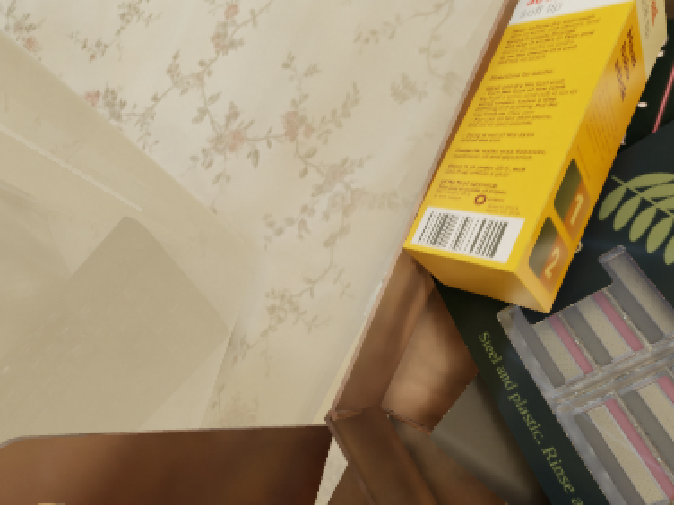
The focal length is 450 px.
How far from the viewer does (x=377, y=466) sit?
19.2cm

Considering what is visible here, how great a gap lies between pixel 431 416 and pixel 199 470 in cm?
15.3

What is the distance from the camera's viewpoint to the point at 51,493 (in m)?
0.105

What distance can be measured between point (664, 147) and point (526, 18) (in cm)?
7.7

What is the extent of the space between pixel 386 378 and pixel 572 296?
0.111 metres

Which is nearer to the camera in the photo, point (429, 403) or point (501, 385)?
point (501, 385)

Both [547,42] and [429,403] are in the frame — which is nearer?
[547,42]

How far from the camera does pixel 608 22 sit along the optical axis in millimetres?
178

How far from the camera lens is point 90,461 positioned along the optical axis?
11.4 centimetres

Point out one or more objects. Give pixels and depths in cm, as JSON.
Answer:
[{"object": "orange long carton", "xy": [570, 115], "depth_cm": 17.0}]

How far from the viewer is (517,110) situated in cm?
18.6

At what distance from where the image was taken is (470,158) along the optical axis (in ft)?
0.623

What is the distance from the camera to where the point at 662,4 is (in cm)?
19.5

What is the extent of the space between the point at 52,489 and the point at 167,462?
3.5 centimetres

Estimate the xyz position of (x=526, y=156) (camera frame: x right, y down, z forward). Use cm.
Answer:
(6.9, -3.3, 17.4)

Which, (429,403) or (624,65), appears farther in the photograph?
(429,403)

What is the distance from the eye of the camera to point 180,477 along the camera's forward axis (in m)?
0.139

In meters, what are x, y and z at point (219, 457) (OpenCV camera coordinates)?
(-0.042, 0.074, 0.153)
